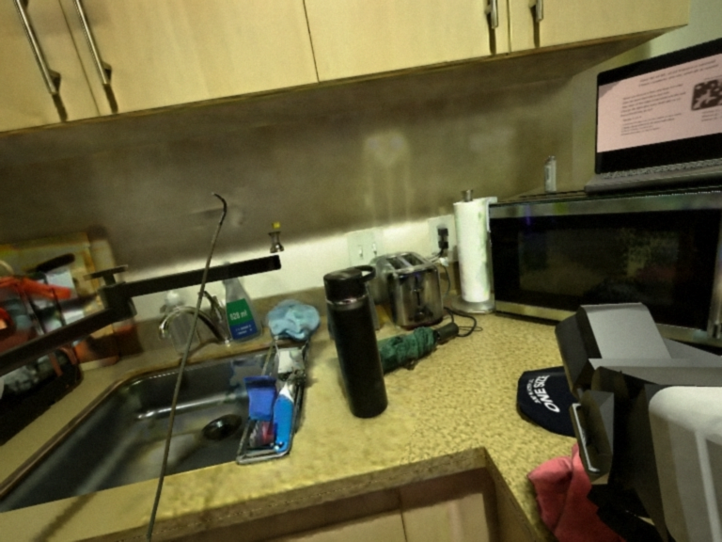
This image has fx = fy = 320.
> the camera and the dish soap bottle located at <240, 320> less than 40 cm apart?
No.
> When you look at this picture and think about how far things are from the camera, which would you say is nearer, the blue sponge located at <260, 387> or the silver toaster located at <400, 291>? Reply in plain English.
The blue sponge is closer.
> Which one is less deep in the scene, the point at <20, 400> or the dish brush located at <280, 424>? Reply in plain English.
The dish brush located at <280, 424> is nearer.
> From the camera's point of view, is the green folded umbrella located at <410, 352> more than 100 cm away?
No.
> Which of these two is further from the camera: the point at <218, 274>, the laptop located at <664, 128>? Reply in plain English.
The laptop located at <664, 128> is further.
